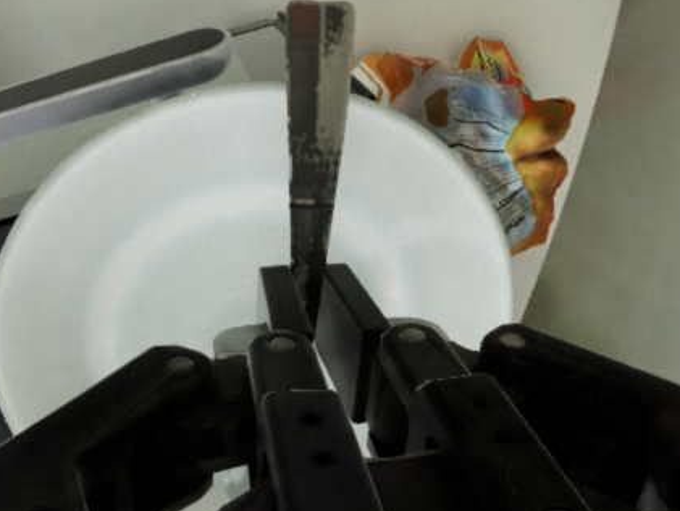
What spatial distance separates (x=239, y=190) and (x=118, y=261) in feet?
0.148

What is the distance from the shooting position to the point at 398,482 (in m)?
0.095

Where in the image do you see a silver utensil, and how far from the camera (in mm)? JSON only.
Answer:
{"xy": [310, 89], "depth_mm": 147}

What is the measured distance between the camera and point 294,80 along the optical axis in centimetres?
14.6

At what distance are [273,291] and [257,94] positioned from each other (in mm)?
69

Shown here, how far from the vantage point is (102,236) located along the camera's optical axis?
0.689ft

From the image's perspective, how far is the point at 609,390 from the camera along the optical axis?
0.377 ft

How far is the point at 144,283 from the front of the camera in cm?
22.4

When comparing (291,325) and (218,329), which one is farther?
(218,329)

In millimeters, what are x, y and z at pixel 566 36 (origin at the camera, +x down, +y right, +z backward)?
(-140, 157, -449)

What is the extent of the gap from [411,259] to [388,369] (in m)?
0.112

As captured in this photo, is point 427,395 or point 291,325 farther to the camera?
point 291,325

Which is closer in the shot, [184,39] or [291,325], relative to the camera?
[291,325]

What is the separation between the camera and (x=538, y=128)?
35.7 cm

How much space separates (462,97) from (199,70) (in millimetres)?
187

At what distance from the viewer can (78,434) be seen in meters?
0.094

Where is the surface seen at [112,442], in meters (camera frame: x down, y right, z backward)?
(0.027, -0.031, -0.096)

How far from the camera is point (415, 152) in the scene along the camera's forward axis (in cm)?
21.2
